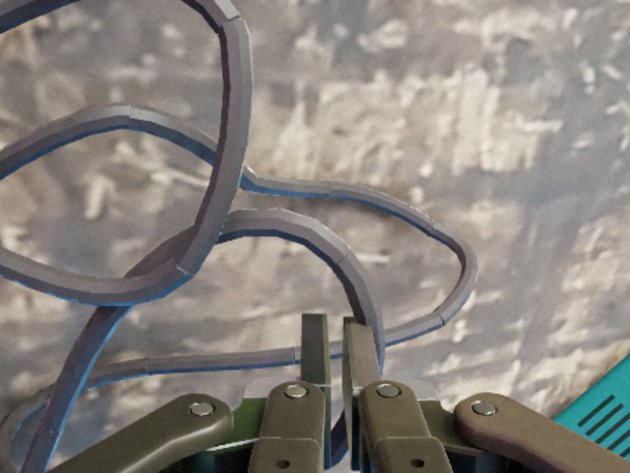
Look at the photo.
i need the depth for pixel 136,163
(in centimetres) 27.6
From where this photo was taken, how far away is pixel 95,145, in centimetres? 26.5
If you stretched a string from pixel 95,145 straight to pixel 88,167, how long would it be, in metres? 0.009
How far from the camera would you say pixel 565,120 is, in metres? 0.361
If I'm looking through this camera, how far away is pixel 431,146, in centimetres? 33.4
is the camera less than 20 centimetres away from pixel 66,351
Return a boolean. False
